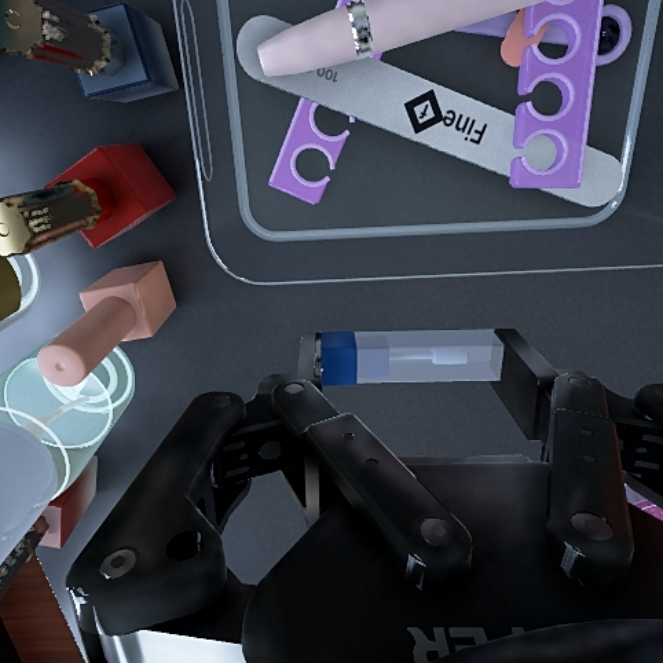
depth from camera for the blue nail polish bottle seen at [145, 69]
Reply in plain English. The blue nail polish bottle seen at [145, 69] lies at roughly 16.5 cm from the camera.
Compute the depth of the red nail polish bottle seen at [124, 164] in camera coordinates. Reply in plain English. The red nail polish bottle seen at [124, 164] appears at a camera distance of 18.4 cm.
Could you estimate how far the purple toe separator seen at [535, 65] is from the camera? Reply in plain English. The purple toe separator seen at [535, 65] is at a depth of 18.5 cm.
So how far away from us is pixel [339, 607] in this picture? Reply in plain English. From the lens, pixel [339, 607] is about 7.1 cm away.
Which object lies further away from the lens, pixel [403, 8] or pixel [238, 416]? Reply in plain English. When pixel [403, 8] and pixel [238, 416] are compared by camera distance, the farther is pixel [403, 8].
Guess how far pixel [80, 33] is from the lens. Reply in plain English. The depth of pixel [80, 33] is 13.1 cm.
